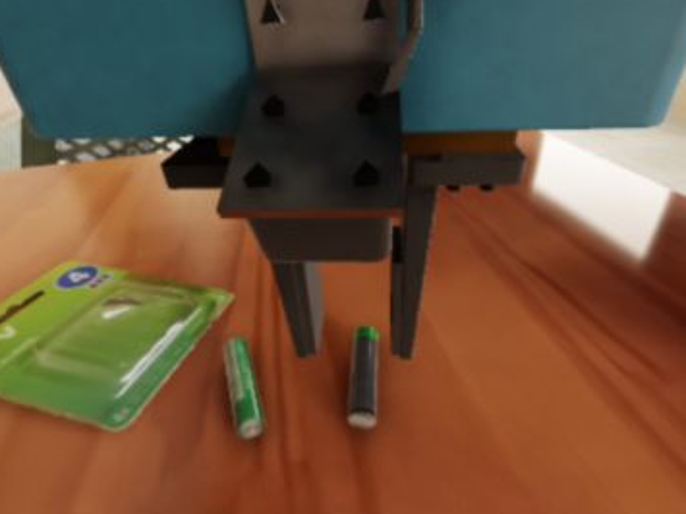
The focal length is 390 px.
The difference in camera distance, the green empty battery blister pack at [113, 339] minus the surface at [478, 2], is 4in.
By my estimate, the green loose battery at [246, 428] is 6in from the camera.
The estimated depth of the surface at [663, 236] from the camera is 9in.
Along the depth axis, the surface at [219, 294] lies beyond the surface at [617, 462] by 3in.
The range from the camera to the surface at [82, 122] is 3in.
